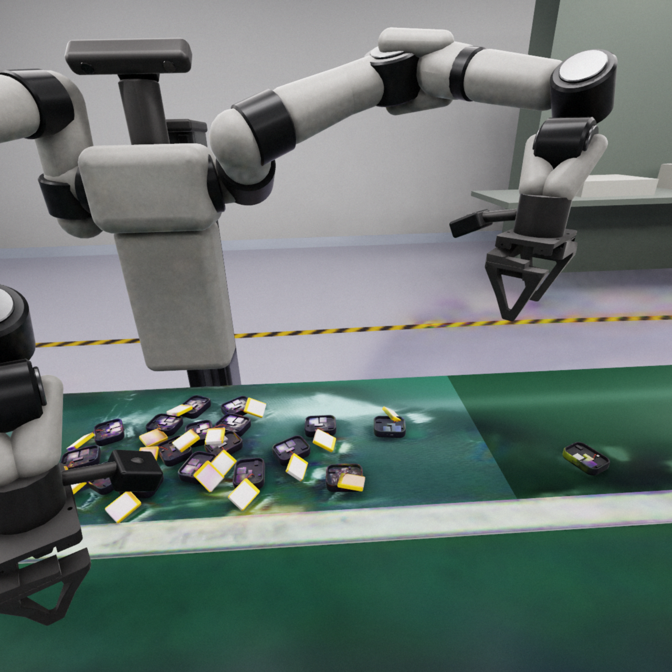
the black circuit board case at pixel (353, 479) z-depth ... 55 centimetres
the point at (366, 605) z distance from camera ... 42 centimetres
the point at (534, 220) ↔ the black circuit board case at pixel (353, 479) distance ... 39 centimetres
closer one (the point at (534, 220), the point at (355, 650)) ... the point at (355, 650)
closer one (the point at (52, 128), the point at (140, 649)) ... the point at (140, 649)
